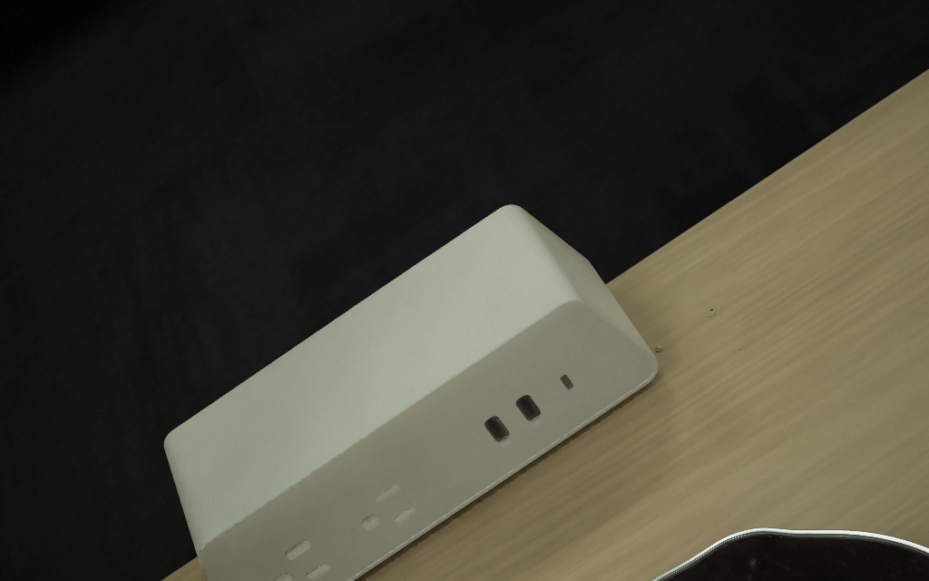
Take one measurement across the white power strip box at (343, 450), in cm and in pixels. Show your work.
Physical size ~ 17.9 cm
Endpoints: (196, 550), (600, 278)
Size in pixels = sqrt((600 - 196)**2 + (550 - 278)**2) = 487 px
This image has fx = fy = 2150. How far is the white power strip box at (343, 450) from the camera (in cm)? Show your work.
Distance = focal length * physical size / size in pixels = 2150 * 17.9 / 487 = 79.0 cm
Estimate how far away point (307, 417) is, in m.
0.80
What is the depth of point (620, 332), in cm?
78.2
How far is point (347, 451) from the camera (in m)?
0.77
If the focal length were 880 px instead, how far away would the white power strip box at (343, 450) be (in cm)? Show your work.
Distance = focal length * physical size / size in pixels = 880 * 17.9 / 487 = 32.3 cm
